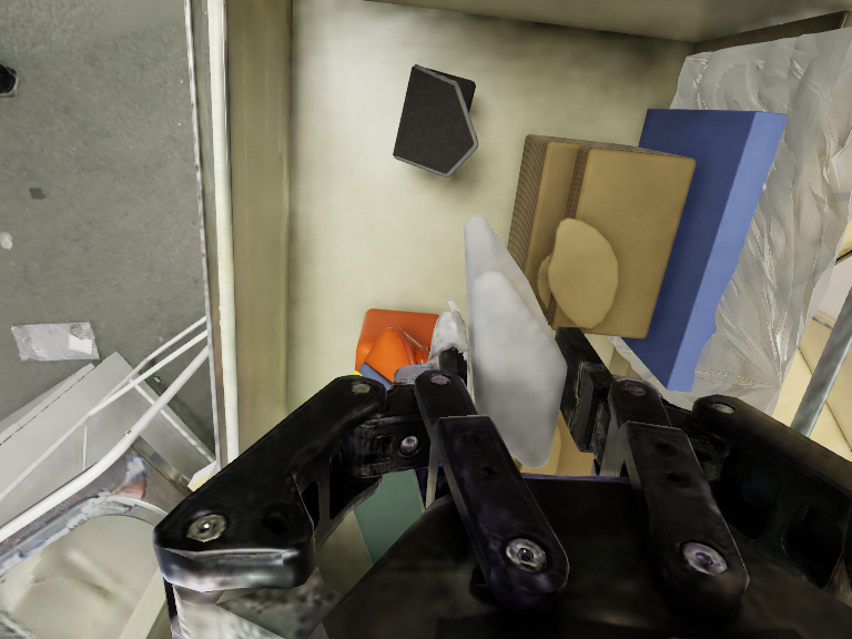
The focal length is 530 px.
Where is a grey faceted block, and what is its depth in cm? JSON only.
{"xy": [515, 352], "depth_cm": 14.3}
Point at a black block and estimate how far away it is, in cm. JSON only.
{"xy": [435, 94], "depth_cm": 33.7}
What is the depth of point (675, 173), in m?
0.341
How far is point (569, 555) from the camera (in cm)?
8.3
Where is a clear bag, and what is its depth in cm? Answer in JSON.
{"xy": [60, 336], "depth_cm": 163.8}
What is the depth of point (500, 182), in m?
0.453
